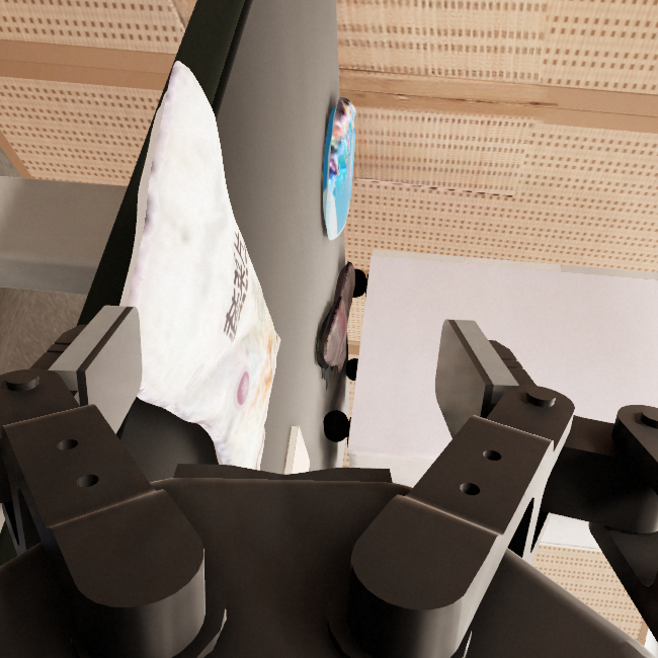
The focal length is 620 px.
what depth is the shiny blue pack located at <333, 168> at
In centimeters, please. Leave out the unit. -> 66.9
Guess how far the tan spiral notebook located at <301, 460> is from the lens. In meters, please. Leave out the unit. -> 0.668
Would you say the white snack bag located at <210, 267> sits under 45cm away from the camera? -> Yep.
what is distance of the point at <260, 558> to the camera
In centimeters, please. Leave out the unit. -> 7.3
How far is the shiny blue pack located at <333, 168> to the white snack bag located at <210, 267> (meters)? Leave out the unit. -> 0.481
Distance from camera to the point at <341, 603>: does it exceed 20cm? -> Nope.
